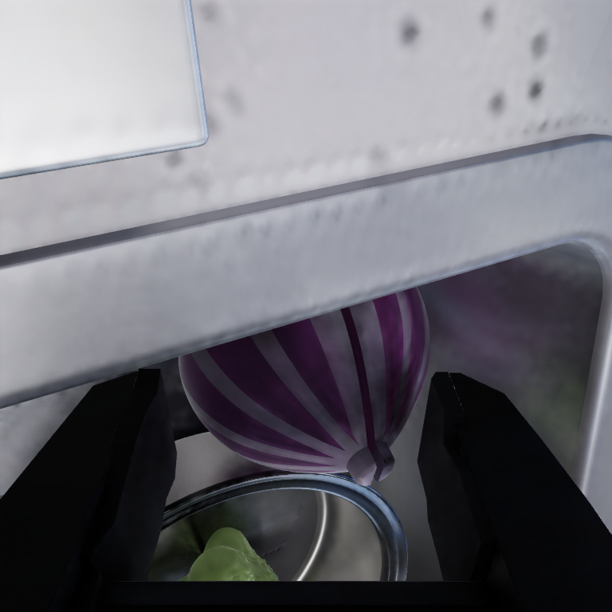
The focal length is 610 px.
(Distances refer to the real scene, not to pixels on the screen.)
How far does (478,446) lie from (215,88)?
0.217ft

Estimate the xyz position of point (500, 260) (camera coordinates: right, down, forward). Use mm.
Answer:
(28, -7, 87)

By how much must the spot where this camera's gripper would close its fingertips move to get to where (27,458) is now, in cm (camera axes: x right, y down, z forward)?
(-6.3, 1.5, 2.2)

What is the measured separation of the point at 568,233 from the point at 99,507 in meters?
0.079

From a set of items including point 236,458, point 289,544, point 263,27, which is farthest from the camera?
point 289,544

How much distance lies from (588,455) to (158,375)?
0.275 ft

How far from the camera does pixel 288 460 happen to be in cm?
11.8

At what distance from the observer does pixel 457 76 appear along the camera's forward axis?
0.075 meters

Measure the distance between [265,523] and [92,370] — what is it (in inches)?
5.07

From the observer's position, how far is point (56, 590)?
7.5cm

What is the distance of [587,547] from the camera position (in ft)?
0.261

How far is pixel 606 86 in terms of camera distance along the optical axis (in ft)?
0.284

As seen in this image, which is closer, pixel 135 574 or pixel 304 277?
pixel 304 277

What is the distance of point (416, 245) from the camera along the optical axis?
0.257ft

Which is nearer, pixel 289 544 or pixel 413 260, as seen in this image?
pixel 413 260

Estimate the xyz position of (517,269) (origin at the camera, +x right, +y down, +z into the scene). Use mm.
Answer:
(41, -7, 118)

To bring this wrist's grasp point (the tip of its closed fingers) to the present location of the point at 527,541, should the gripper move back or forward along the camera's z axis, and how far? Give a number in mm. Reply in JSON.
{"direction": "back", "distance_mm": 37}

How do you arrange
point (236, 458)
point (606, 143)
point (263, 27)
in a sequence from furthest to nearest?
point (236, 458) > point (606, 143) > point (263, 27)

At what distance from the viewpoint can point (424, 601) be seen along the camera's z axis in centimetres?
8.2

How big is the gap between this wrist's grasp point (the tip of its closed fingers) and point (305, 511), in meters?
0.080

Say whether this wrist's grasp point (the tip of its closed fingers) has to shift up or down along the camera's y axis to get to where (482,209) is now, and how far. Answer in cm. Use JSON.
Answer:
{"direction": "up", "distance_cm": 3.4}

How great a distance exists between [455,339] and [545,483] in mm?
54

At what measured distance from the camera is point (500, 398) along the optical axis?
105 millimetres

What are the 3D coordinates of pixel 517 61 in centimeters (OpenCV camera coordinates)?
(2.7, -3.1, 7.8)

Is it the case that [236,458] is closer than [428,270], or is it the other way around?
[428,270]

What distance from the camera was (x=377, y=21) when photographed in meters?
0.067

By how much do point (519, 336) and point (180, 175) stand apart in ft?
0.275
